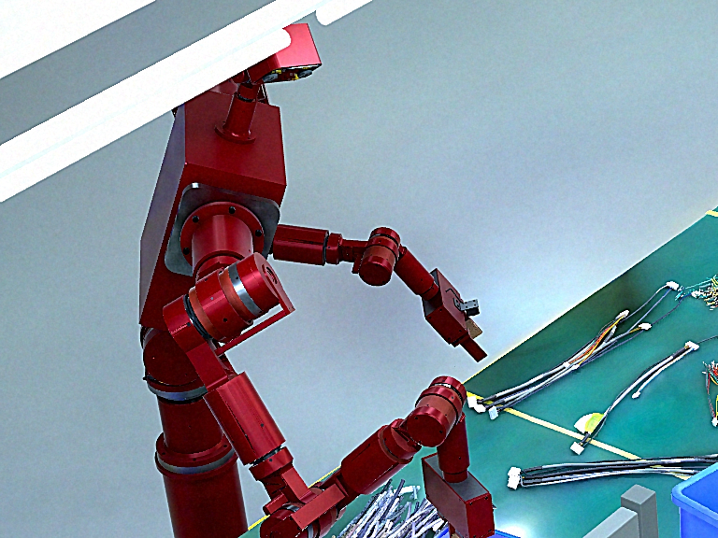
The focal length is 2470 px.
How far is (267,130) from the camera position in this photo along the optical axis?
3.982m

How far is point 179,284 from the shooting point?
12.790 feet

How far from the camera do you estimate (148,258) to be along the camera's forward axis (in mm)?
4005

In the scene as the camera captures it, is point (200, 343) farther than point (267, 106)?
No

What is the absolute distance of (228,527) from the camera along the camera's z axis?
4239mm

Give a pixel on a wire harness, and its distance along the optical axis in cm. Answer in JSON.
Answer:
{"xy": [584, 422], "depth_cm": 406.5}

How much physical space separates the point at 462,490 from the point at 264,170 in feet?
2.023

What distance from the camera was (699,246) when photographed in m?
4.546

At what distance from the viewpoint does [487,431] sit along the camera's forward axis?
4.093 m

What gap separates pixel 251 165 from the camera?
3.851m

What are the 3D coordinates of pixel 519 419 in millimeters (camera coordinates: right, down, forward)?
(267, 252, 4113)

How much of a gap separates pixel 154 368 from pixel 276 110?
1.537 feet

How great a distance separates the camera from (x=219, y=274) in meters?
3.639

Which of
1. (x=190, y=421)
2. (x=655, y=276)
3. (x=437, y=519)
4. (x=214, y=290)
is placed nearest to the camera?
(x=214, y=290)

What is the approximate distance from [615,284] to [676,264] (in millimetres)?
125

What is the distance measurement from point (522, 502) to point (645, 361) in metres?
0.444

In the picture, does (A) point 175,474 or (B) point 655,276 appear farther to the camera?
(B) point 655,276

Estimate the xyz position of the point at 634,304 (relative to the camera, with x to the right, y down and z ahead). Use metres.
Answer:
(0.490, 0.062, 4.394)
